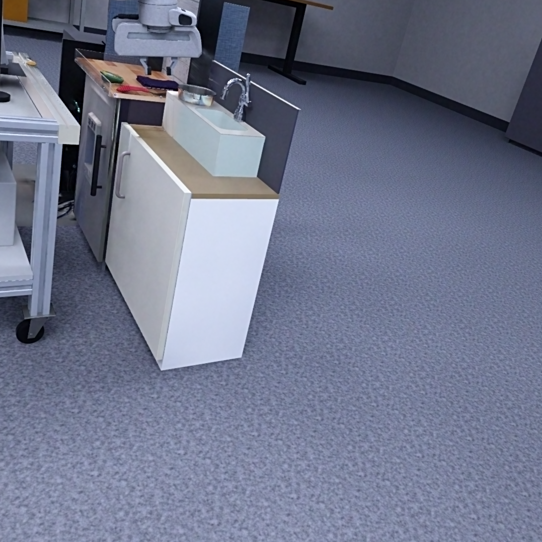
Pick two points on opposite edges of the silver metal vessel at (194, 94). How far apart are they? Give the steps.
True size ≈ 8.8 cm
Edges: (178, 91), (214, 99)
Size in pixels = √((214 - 178)² + (99 - 91)²) = 37 px
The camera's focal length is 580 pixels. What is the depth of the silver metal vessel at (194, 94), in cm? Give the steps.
Distance = focal length · true size / size in pixels = 580 · 8.8 / 37 = 137.9 cm
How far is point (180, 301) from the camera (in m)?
1.230
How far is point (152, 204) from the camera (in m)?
1.275
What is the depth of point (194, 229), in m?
1.167
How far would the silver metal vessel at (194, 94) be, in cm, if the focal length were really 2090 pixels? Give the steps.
Distance = focal length · true size / size in pixels = 2090 · 8.8 / 37 = 497.1 cm
